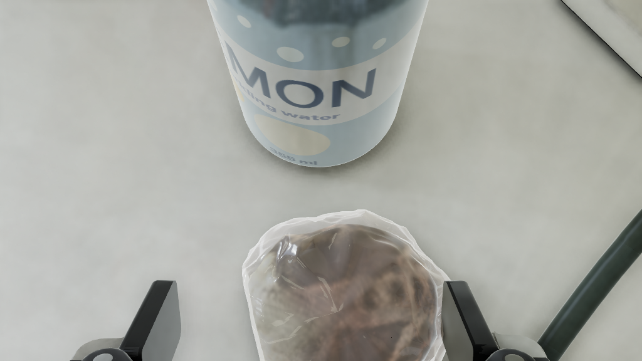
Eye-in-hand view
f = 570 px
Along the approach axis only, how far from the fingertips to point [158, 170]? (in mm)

50 mm

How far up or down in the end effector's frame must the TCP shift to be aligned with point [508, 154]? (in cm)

up by 3.0 cm

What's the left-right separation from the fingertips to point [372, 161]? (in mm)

right by 24 mm

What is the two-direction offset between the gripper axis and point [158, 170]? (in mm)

left by 64 mm and up by 24 mm

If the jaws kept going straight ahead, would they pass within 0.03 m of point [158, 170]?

no

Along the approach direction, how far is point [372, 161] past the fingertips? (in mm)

52 mm

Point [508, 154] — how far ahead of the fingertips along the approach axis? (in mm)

53 mm

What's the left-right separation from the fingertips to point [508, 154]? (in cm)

right by 8.1 cm

